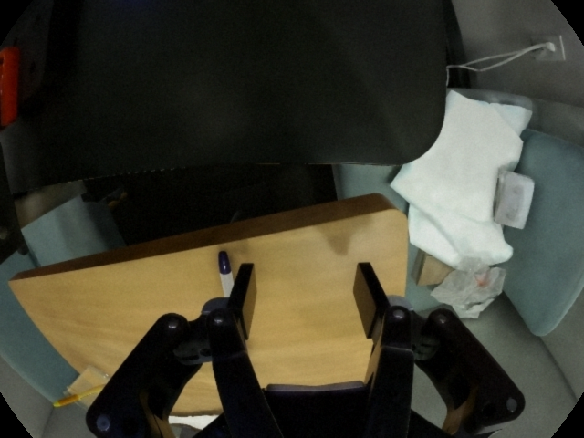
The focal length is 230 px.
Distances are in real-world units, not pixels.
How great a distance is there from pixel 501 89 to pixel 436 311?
34.65 inches

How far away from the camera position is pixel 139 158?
7.2 cm

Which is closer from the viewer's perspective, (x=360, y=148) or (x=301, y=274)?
(x=360, y=148)

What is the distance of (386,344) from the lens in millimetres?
68

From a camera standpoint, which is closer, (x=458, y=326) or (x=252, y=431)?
(x=252, y=431)

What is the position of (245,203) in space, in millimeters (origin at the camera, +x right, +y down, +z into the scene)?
(-188, -64, 920)

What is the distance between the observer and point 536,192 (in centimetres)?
32.4

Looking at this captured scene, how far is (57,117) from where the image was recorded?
0.061m

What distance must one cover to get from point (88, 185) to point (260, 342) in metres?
0.189

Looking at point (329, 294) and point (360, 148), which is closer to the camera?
point (360, 148)

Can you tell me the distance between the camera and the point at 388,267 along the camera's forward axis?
15.4cm

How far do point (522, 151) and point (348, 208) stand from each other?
569 mm

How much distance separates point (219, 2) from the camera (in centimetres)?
4.9

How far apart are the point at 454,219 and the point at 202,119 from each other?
20.43 inches

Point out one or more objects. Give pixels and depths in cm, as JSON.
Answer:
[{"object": "small carton", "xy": [429, 267], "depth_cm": 46.5}, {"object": "pen", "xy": [223, 257], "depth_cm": 14.2}, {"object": "small box", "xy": [507, 197], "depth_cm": 36.4}, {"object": "white cloth", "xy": [439, 211], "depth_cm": 41.0}, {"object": "plastic bag", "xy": [460, 288], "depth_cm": 45.4}]

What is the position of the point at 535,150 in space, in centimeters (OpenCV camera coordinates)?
(54.6, -15.5, 30.3)

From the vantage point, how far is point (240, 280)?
0.108m

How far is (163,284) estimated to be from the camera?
0.161m
